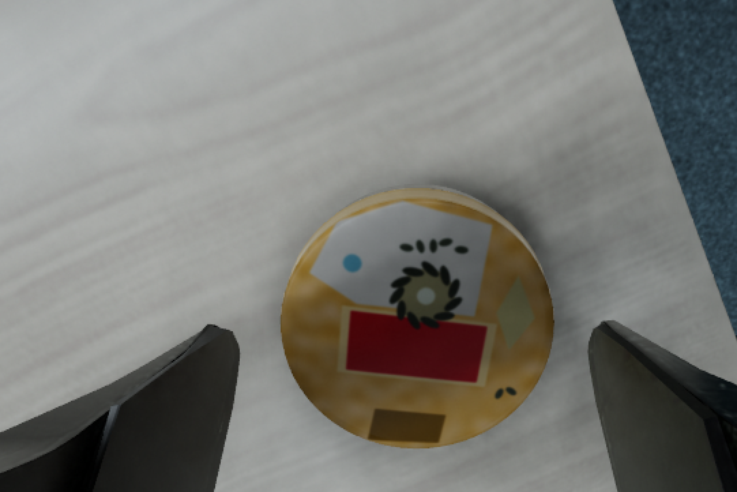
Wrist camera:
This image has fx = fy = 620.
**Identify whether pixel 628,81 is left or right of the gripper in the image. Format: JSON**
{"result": "right"}

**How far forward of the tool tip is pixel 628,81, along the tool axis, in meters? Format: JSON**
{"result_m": 0.05}

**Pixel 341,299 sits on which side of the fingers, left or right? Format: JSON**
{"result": "left"}

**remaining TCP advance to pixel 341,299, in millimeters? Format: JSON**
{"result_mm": 8}

